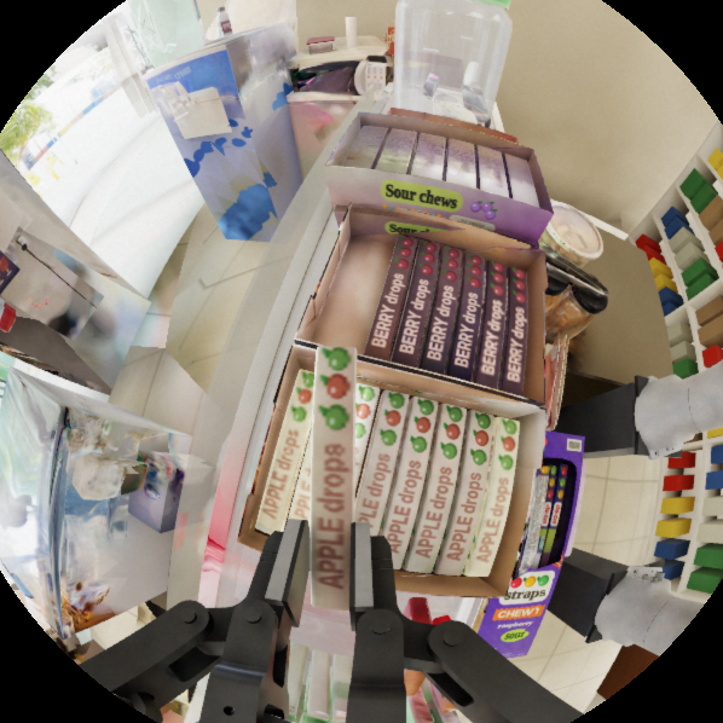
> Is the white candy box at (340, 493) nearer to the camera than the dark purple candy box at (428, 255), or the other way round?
The white candy box.
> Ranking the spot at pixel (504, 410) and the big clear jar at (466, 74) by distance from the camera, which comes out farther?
The big clear jar at (466, 74).
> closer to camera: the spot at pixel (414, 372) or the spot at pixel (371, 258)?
The spot at pixel (414, 372).
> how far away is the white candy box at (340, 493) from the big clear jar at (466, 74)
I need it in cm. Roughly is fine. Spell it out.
Thirty-nine centimetres.
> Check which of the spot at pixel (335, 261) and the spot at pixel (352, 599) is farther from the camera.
The spot at pixel (335, 261).
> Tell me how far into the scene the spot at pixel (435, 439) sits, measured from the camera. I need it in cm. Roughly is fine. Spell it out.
Sixteen centimetres.
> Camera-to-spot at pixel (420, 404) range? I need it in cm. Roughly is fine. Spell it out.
Seventeen centimetres.
